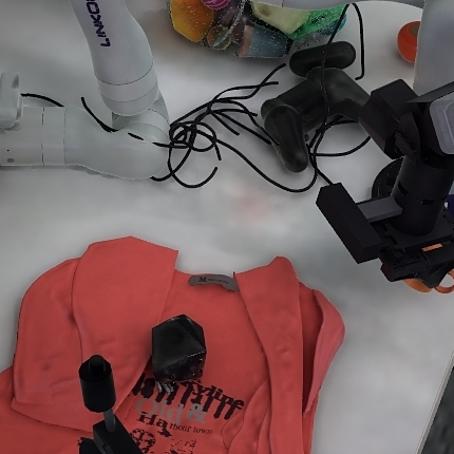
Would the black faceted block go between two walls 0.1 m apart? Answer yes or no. Yes.
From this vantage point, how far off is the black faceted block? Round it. The camera is 1.9 m from the black faceted block.
